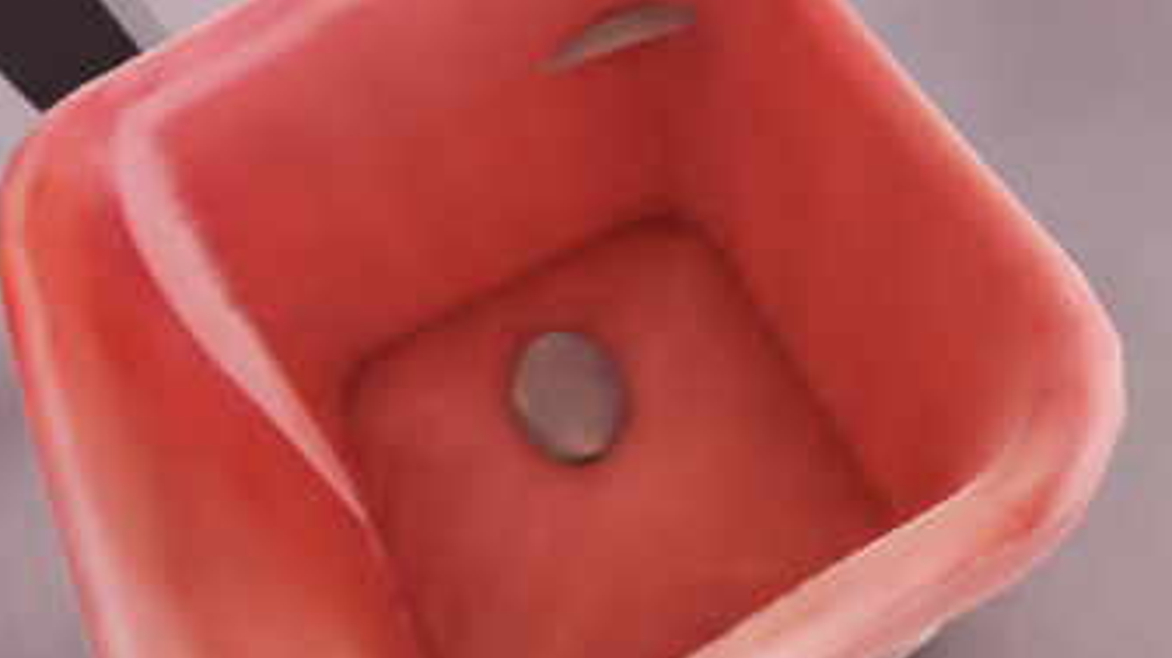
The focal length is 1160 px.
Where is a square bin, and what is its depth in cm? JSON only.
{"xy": [526, 68], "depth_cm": 33.6}
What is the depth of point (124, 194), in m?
0.308
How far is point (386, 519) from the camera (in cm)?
39.6
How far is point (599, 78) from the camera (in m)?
0.350
